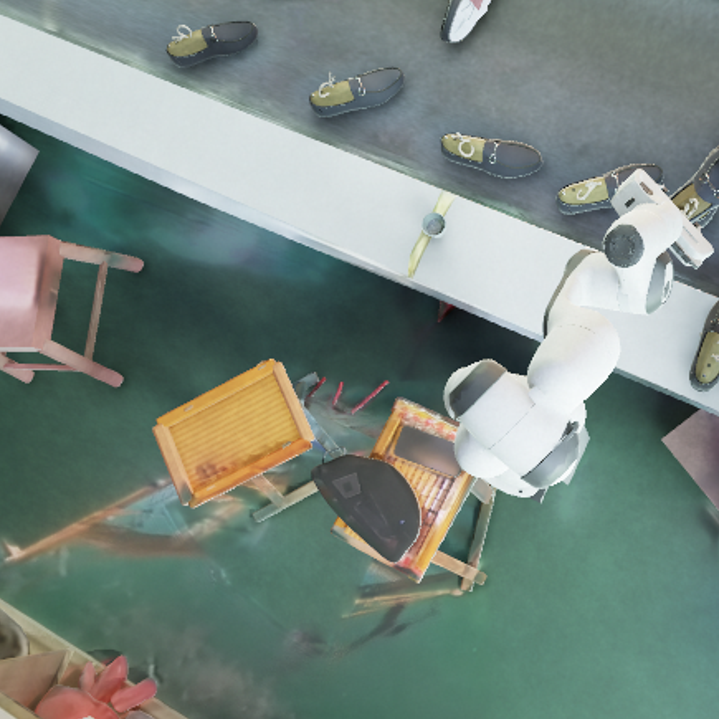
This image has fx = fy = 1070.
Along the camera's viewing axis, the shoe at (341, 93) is 249 cm out.
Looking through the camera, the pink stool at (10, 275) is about 292 cm away.
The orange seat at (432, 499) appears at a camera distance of 257 cm.
